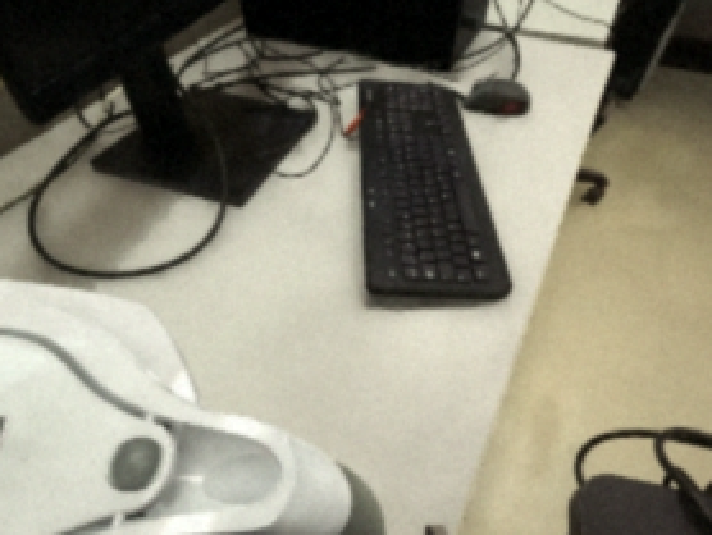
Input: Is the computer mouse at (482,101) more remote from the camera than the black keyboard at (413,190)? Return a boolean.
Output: true
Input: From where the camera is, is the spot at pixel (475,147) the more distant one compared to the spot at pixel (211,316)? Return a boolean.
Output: true
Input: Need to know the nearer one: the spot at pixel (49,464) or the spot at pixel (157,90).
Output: the spot at pixel (49,464)
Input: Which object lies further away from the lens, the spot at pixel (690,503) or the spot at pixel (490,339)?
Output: the spot at pixel (490,339)
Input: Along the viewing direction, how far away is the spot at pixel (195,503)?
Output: 118 millimetres
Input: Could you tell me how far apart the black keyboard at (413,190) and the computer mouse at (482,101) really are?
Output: 270 millimetres
